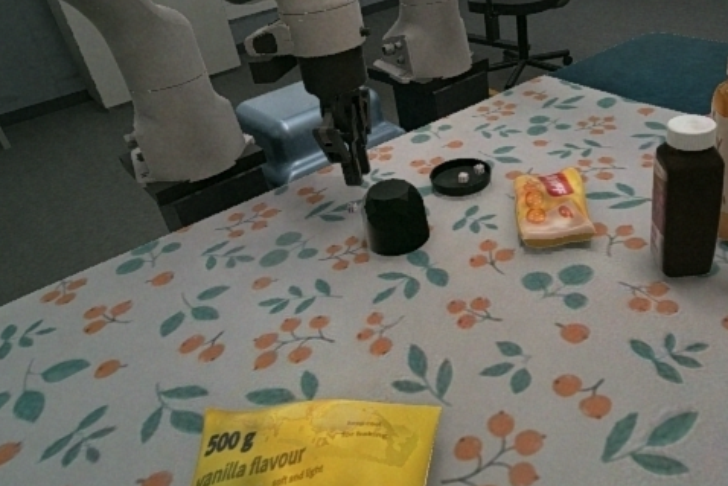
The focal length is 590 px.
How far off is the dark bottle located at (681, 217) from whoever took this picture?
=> 53.8 cm
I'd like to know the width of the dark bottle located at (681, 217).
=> 6.1 cm
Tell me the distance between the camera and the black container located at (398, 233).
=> 65.8 cm
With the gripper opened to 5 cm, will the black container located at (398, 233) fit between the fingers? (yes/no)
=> No
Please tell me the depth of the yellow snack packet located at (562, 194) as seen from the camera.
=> 69.0 cm
